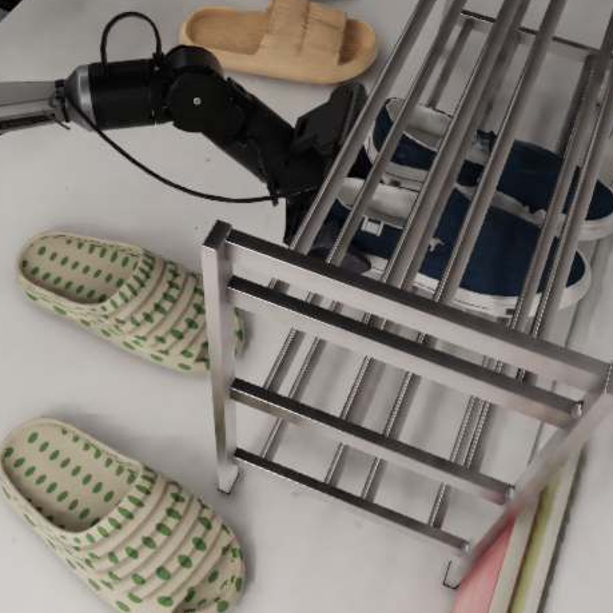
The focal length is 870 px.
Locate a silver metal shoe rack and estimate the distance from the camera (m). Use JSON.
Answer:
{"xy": [472, 333], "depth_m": 0.448}

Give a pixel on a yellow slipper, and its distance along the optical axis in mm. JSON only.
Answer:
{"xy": [291, 26], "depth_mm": 1055}

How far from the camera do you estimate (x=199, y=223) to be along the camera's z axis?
975 millimetres

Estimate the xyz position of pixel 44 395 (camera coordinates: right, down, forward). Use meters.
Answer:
(-0.255, 0.087, 0.860)

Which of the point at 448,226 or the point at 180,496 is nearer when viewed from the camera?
the point at 180,496

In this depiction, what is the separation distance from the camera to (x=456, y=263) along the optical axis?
1.737 feet

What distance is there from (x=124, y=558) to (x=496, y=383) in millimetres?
385

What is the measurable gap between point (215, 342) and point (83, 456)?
1.027 feet

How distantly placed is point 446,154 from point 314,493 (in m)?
0.323

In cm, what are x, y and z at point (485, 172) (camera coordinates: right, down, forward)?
(11.8, -8.8, 56.9)

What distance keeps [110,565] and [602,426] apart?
1.332 feet

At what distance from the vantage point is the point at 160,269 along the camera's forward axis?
859 millimetres

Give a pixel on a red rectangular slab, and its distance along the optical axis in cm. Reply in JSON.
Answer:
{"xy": [481, 584], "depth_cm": 65.3}

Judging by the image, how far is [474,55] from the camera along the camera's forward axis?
3.731 ft

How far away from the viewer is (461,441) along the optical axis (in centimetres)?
77.5

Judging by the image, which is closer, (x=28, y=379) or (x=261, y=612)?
(x=261, y=612)

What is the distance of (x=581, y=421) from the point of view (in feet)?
1.508

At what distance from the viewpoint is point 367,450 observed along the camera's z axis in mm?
627

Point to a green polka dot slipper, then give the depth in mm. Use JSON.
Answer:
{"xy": [166, 557], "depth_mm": 730}

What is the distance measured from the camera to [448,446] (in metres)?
0.854

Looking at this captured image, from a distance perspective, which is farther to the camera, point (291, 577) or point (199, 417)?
point (199, 417)
